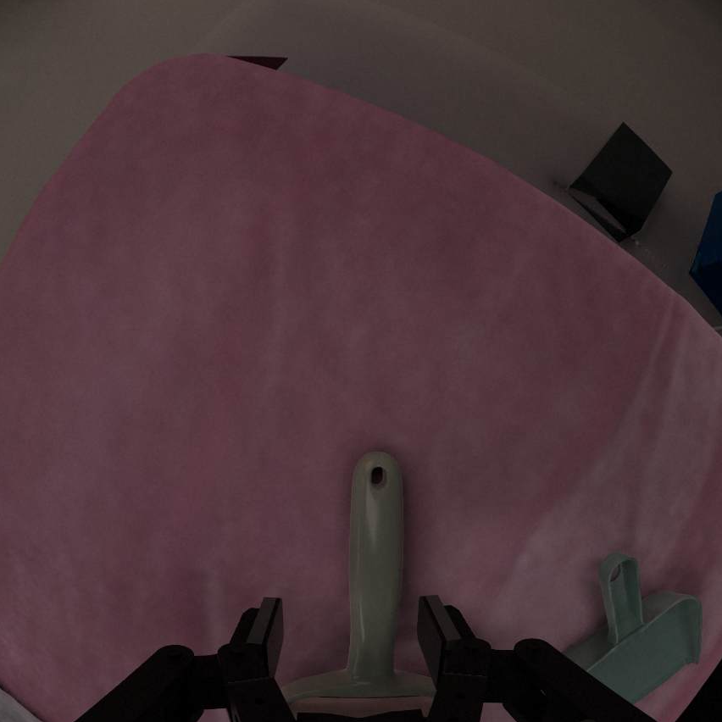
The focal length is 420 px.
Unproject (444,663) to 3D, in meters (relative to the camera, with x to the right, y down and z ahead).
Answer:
(0.029, 0.099, 0.109)

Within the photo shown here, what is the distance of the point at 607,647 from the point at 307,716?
0.219 meters

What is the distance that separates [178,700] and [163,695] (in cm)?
1.8

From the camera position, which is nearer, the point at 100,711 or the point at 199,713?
the point at 100,711

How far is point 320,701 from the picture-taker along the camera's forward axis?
0.610ft

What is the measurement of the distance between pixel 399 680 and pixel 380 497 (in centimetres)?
10.1

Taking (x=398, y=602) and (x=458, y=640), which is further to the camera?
(x=398, y=602)

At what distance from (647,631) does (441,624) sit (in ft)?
0.772

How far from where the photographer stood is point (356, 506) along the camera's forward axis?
0.629 feet

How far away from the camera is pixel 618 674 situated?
20.7 centimetres

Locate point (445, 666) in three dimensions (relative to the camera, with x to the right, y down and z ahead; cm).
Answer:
(2.9, 9.9, 10.8)

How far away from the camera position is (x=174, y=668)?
86mm

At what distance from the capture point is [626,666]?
208mm

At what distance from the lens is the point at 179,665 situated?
0.287 ft

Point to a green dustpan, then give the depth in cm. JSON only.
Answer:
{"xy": [631, 633], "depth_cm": 18.1}

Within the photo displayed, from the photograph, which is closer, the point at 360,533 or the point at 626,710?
the point at 626,710

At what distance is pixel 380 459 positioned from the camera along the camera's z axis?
20.3 cm

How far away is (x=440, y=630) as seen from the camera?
0.384ft
